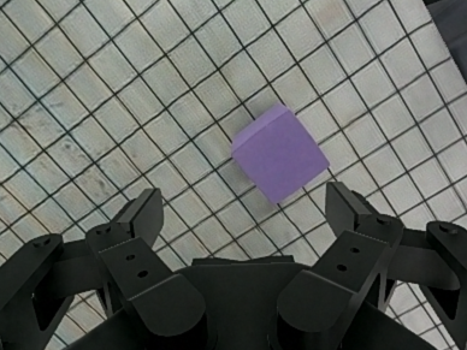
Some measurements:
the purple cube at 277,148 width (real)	7 cm.
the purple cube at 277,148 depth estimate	26 cm.
